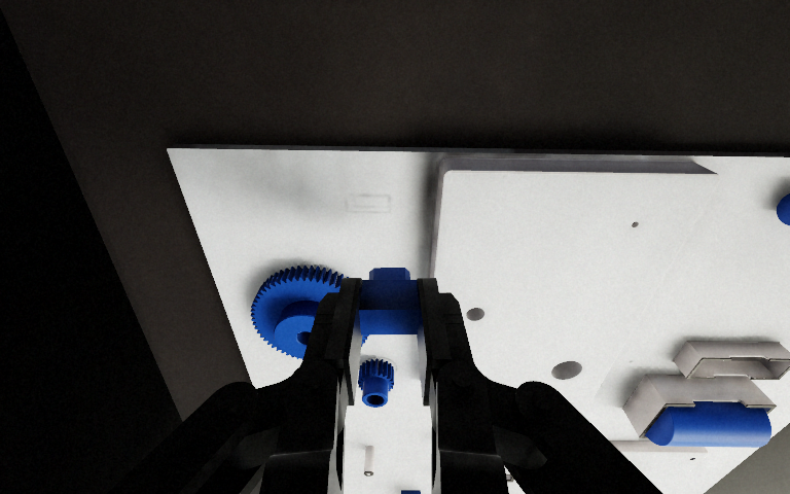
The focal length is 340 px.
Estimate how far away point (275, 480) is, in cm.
6.2
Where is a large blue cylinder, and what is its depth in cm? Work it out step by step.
Location: (678, 425)
Opposite edges: (708, 401), (708, 446)
Span in pixels = 446 − 401 = 45 px
True span ≈ 2.6 cm
Depth = focal length × true span ÷ span in pixels = 340 × 2.6 ÷ 45 = 19.6 cm
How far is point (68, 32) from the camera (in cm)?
12.2
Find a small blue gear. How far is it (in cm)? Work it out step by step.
Location: (382, 383)
Opposite edges: (357, 382), (393, 382)
Span in pixels = 393 − 357 = 36 px
True span ≈ 2.2 cm
Depth = focal length × true span ÷ span in pixels = 340 × 2.2 ÷ 36 = 20.8 cm
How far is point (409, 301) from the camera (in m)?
0.117
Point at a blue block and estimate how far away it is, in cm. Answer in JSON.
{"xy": [394, 288], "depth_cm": 12.3}
